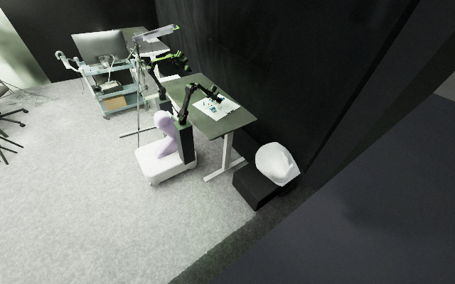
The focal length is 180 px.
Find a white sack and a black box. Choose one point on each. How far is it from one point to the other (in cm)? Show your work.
White sack: at (272, 156), depth ≈ 201.8 cm
Black box: at (254, 180), depth ≈ 202.7 cm
Offset across the image ≈ 33.7 cm
Depth offset = 202.7 - 201.8 = 0.9 cm
Distance = √(offset across the image² + depth offset²) = √(33.7² + 0.9²) = 33.7 cm
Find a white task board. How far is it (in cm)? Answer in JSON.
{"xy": [222, 112], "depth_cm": 197.1}
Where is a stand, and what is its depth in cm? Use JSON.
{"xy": [155, 33], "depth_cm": 167.9}
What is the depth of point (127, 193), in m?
2.108
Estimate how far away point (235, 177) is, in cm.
209.9
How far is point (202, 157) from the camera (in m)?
2.543
